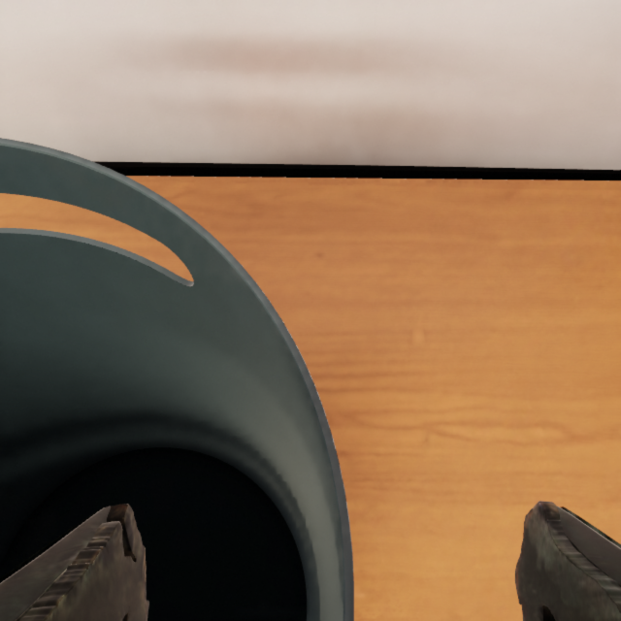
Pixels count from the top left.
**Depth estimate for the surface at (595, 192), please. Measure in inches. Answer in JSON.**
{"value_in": 20.0}

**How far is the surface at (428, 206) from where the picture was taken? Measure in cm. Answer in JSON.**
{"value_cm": 50.6}

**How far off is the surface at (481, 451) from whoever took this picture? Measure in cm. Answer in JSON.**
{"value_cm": 42.5}

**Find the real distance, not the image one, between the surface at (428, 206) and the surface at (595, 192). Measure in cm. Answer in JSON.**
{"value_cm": 12.9}

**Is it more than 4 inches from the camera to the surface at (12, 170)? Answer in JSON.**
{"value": true}

